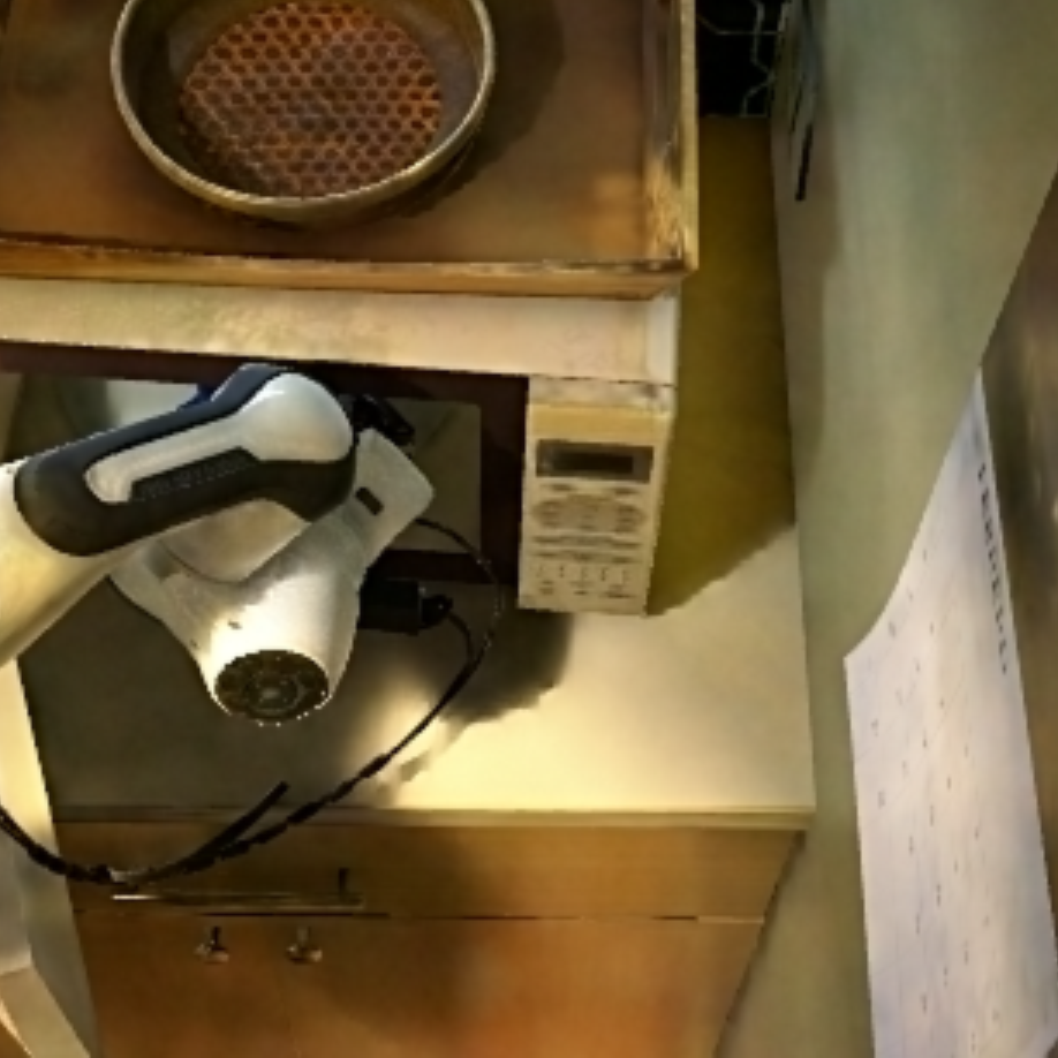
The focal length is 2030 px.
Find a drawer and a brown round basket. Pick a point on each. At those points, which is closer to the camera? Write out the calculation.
Drawer: pixel (675, 866), depth ≈ 156.8 cm
Brown round basket: pixel (250, 108), depth ≈ 137.2 cm
Comparison: 137.2 < 156.8
Closer to the camera: brown round basket
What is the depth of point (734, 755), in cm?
148.2
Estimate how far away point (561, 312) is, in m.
1.305
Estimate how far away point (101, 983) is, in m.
1.855
